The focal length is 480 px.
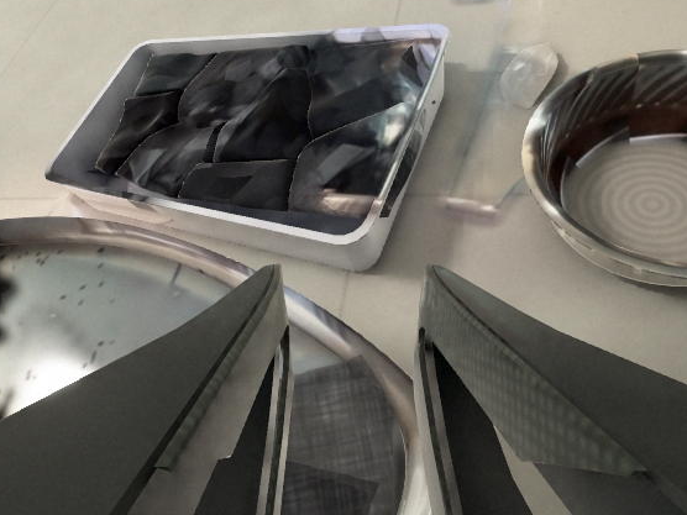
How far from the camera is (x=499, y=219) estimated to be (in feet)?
1.20

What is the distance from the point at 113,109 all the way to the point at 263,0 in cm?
25.1

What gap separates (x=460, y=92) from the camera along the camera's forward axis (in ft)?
1.44

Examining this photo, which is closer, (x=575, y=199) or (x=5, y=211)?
(x=575, y=199)

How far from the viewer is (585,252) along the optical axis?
309 mm

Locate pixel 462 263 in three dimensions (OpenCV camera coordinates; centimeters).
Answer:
(8.8, 0.4, 35.4)

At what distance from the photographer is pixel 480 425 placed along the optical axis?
0.08 meters

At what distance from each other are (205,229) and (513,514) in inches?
14.66

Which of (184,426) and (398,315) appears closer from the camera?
(184,426)

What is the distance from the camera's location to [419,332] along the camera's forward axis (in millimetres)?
84

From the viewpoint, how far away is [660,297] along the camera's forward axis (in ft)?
1.01

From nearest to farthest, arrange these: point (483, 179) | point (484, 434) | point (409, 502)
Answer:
point (484, 434)
point (409, 502)
point (483, 179)

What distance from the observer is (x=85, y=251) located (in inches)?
9.07

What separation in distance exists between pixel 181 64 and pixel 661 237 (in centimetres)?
46.3

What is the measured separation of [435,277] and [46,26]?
897 mm

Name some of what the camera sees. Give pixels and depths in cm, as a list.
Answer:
- black glossy scrap (156, 172): 41.3 cm

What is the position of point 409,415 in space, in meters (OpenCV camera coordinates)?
(0.021, 0.050, 0.153)

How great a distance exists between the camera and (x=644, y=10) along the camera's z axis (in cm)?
43.2
